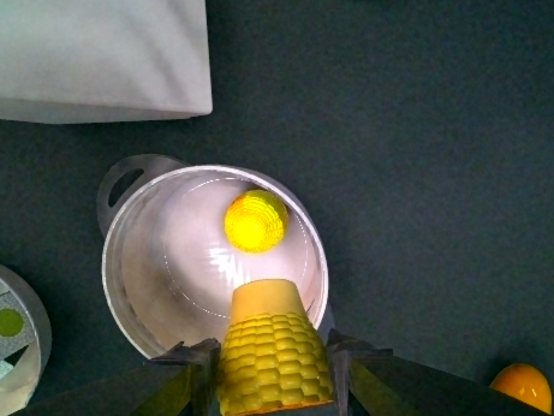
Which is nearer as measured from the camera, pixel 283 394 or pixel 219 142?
pixel 283 394

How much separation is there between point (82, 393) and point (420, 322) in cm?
21.2

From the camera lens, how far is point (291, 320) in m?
0.112

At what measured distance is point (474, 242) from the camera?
22.0 cm

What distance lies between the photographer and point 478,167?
8.36 inches

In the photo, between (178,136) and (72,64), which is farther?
(178,136)

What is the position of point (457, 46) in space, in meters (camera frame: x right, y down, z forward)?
(0.100, -0.090, 0.202)

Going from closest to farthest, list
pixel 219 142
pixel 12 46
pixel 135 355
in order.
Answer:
pixel 12 46
pixel 219 142
pixel 135 355

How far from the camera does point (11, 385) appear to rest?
10.15 inches

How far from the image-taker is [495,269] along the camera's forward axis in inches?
8.74

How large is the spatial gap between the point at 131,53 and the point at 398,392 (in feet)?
0.531

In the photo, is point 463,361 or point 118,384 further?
point 463,361

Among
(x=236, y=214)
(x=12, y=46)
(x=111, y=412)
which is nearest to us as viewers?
(x=111, y=412)

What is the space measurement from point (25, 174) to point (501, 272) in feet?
1.023

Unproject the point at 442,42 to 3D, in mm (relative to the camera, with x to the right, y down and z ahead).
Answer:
(92, -92, 203)

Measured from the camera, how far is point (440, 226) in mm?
220

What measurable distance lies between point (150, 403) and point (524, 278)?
9.18 inches

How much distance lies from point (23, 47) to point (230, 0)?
12.0 centimetres

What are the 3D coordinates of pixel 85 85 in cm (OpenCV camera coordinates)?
(-7.6, -4.9, 14.4)

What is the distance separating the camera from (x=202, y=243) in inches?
9.18

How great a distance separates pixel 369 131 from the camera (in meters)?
0.215

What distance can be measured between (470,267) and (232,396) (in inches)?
7.11

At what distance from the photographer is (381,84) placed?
8.25 inches
